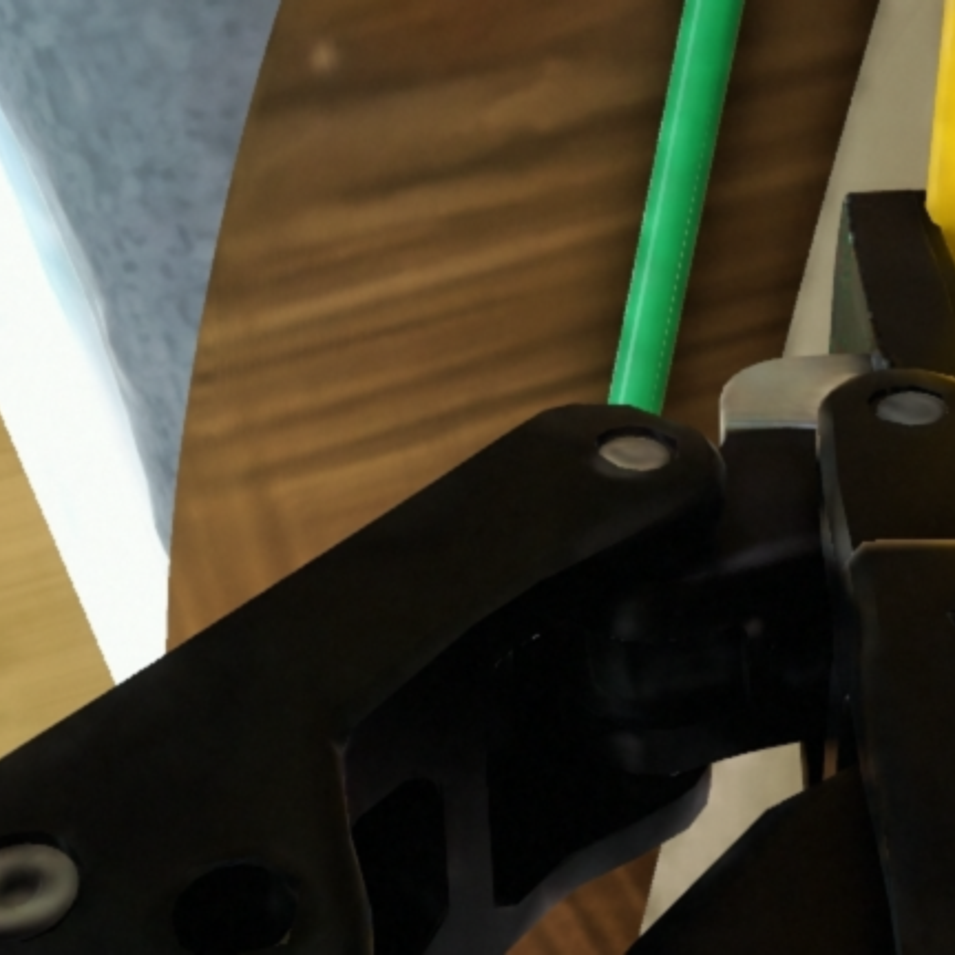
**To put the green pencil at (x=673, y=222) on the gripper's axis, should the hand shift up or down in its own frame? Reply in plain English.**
You'd move down.

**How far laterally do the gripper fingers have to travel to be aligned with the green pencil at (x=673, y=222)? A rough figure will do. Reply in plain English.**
My estimate is 2 centimeters to the left.

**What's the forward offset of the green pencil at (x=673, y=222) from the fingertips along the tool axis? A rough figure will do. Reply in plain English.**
Something like 12 centimeters.

